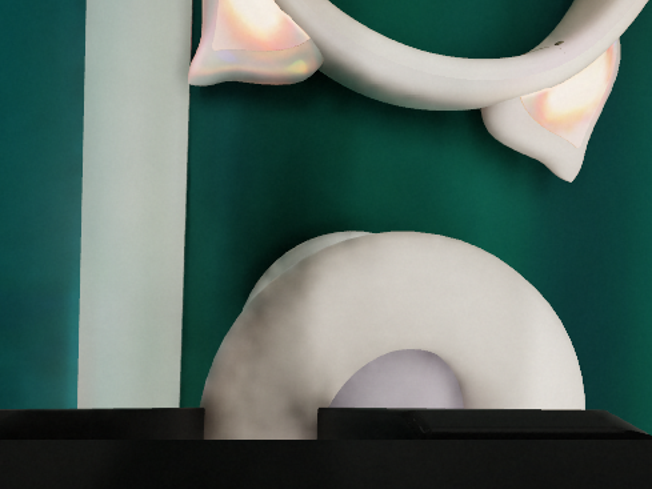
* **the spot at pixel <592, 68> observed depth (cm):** 17.0
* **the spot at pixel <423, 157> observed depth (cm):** 19.7
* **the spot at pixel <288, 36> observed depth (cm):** 14.9
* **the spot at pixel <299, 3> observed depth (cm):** 14.5
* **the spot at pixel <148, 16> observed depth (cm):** 15.9
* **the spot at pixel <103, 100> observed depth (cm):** 15.6
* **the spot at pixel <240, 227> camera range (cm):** 17.6
